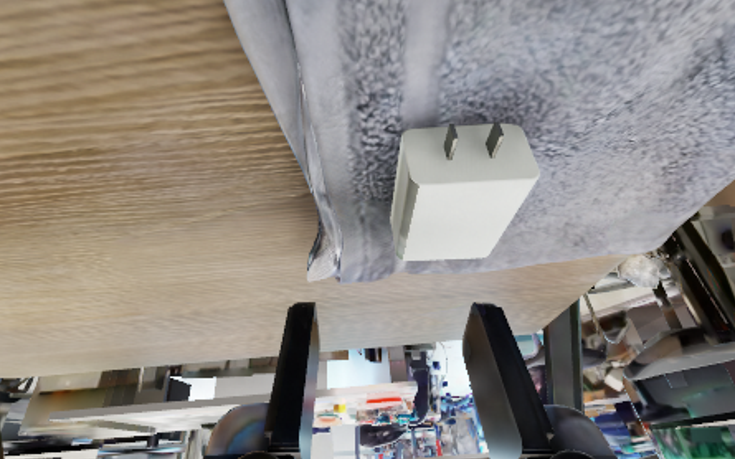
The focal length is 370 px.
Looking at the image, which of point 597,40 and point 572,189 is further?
point 572,189

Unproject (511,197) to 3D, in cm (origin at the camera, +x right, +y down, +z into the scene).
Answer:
(4.3, -1.0, 11.2)

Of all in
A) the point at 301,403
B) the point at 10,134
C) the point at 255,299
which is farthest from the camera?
the point at 255,299

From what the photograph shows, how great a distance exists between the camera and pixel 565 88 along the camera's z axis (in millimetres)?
103

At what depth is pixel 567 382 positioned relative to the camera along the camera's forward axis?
40.9 centimetres

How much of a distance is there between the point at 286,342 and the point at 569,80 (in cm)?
10.1

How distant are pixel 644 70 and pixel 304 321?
0.112m

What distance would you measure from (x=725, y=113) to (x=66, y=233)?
0.920 feet

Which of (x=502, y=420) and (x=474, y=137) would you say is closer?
(x=502, y=420)

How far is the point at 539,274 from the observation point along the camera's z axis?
0.921 feet

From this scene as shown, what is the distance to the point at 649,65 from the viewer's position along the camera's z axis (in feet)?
0.327

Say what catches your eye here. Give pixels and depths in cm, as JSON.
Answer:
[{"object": "white charger", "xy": [456, 177], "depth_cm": 10.5}]

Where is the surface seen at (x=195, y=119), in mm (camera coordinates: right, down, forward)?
(-62, -40, 130)

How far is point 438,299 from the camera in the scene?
0.309 m

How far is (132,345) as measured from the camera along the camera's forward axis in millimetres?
354

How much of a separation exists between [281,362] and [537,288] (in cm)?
27.0

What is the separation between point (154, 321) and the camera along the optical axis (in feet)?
0.986

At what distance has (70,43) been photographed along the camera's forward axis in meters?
0.103
